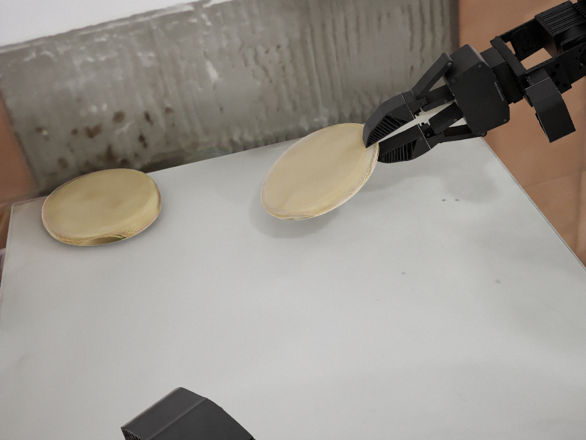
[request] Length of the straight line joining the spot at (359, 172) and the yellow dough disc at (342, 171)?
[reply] 1.0 inches
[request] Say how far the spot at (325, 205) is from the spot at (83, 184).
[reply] 14.1 inches
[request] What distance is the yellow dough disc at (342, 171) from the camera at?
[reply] 36.0 inches
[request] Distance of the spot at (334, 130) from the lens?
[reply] 38.9 inches
